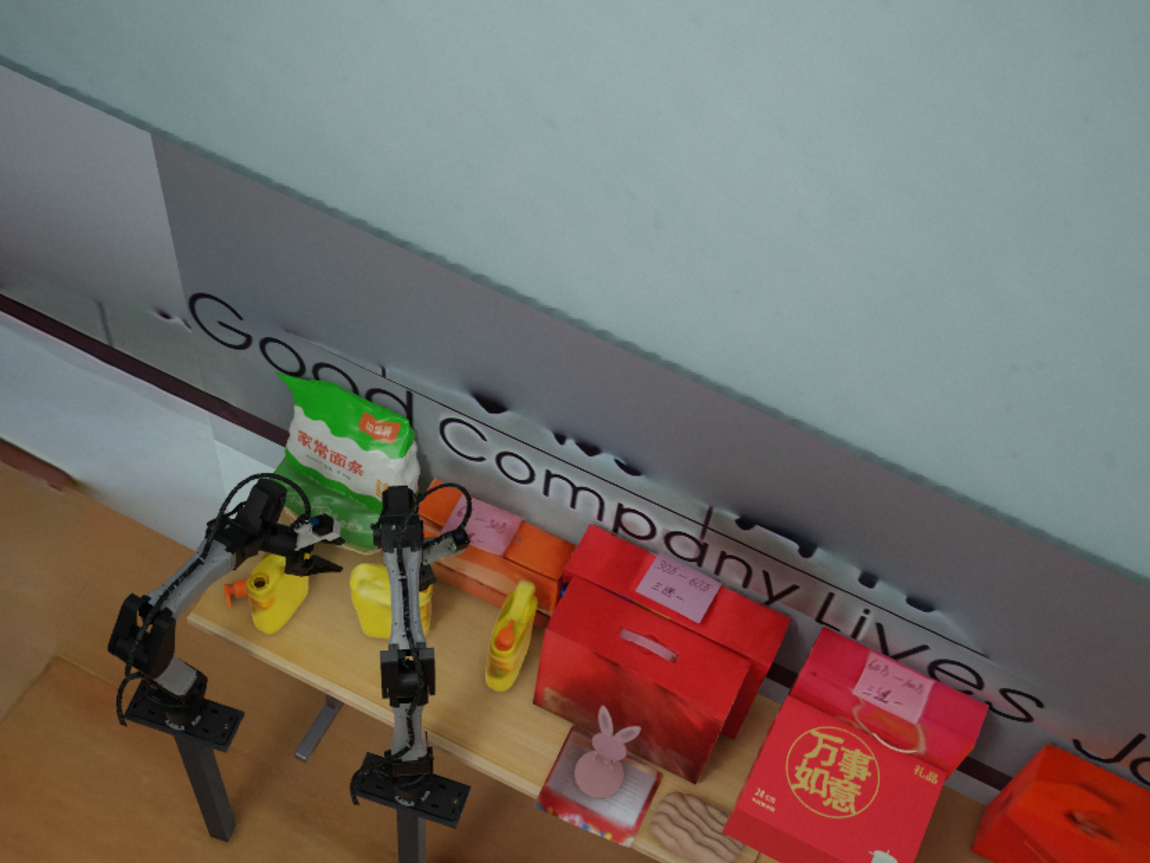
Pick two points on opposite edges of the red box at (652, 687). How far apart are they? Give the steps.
Physical size: about 35.6 cm
Edge pixels: (543, 634), (724, 723)
Size in pixels = sqrt((724 - 543)^2 + (723 - 634)^2) = 202 px
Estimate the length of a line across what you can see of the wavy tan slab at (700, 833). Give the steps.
Physical size: about 17.1 cm
Edge pixels: (657, 810), (737, 854)
Size in pixels = sqrt((737 - 657)^2 + (854 - 810)^2) = 91 px
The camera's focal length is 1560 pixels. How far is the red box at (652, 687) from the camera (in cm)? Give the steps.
Depth = focal length * physical size / size in pixels = 1560 * 35.6 / 202 = 274.9 cm
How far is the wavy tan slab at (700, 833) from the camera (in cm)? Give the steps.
Depth = focal length * physical size / size in pixels = 1560 * 17.1 / 91 = 293.1 cm
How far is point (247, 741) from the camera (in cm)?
369.4
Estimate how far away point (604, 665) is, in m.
2.779
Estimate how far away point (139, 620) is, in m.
3.828
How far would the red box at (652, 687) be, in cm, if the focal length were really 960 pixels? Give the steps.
Depth = focal length * physical size / size in pixels = 960 * 35.6 / 202 = 169.2 cm
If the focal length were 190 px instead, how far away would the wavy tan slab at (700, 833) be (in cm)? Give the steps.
Depth = focal length * physical size / size in pixels = 190 * 17.1 / 91 = 35.7 cm
